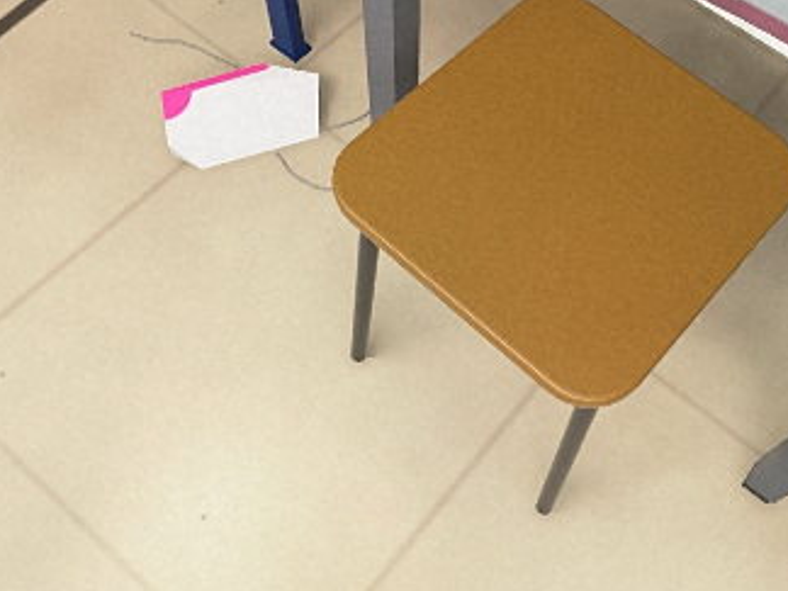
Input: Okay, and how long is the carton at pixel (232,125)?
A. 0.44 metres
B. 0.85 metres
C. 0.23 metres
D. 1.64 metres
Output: C
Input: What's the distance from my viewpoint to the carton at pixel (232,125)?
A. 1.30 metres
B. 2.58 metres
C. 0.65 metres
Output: A
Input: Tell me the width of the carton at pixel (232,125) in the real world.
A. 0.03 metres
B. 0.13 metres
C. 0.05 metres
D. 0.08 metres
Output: B
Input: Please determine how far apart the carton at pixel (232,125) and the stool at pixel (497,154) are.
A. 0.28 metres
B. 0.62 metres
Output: B
